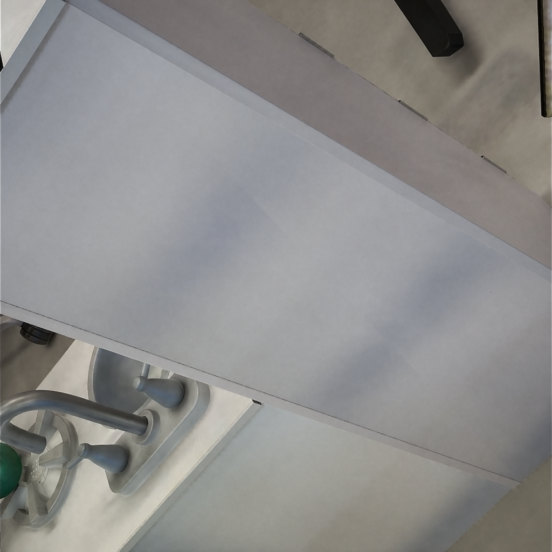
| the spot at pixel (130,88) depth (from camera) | 698 millimeters. |
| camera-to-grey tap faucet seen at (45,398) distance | 956 millimeters. |
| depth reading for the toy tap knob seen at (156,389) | 991 millimeters. |
